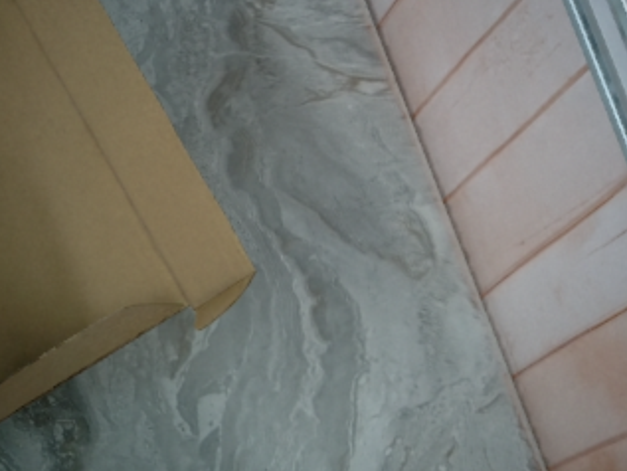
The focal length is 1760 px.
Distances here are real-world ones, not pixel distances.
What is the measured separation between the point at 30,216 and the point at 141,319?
0.105 meters

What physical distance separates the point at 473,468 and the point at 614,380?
151mm

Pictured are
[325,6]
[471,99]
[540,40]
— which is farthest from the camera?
[325,6]

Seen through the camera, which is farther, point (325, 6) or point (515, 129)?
point (325, 6)

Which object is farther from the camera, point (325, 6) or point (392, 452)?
point (325, 6)

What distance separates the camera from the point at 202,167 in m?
1.277

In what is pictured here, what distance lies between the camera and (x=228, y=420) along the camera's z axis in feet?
4.028

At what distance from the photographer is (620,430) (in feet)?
3.808

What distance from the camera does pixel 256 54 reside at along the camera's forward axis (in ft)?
4.302

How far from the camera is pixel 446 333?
4.199 feet

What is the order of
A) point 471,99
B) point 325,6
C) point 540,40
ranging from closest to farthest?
point 540,40 < point 471,99 < point 325,6

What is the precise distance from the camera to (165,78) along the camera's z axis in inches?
50.81

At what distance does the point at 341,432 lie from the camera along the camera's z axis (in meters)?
1.242

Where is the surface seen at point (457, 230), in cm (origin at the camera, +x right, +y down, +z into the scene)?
(10.8, -0.4, 131.3)

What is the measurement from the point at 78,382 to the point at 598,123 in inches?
15.76

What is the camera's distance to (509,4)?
1.150 metres

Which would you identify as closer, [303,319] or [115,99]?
[115,99]

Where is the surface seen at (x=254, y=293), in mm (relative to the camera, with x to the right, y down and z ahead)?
(-42, 42, 1258)

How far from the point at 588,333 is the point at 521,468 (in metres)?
0.145

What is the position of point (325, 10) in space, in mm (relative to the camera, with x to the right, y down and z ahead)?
(9, -170, 1334)

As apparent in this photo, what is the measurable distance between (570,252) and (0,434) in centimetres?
40.2

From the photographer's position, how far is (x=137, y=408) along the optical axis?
1.217 meters

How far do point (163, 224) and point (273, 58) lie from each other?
231 mm
